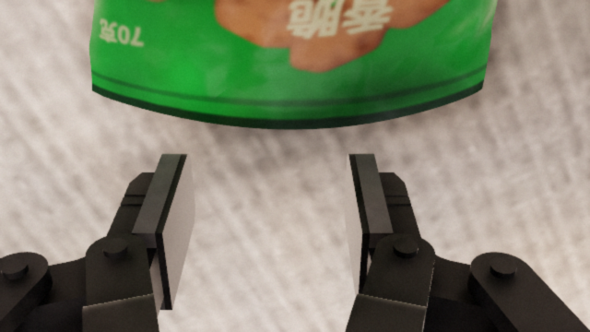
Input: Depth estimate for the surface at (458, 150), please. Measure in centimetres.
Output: 19.3 centimetres.
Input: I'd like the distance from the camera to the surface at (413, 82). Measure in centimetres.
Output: 16.7 centimetres.
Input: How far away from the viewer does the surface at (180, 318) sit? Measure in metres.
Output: 0.223 metres.
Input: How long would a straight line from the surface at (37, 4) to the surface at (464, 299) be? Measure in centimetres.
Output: 13.1 centimetres.
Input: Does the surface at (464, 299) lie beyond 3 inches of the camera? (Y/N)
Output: Y.
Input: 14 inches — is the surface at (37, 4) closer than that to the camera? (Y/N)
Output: Y.
